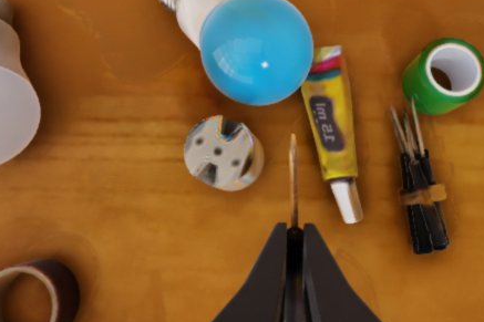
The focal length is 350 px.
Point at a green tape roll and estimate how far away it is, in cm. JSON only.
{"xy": [461, 71], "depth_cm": 19.8}
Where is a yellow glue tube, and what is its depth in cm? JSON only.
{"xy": [340, 162], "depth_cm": 18.2}
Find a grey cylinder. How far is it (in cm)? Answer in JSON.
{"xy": [224, 154], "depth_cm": 15.7}
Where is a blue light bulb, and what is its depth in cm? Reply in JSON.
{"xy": [237, 54], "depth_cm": 15.6}
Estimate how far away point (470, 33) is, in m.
0.22
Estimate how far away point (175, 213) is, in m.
0.19
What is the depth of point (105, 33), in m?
0.21
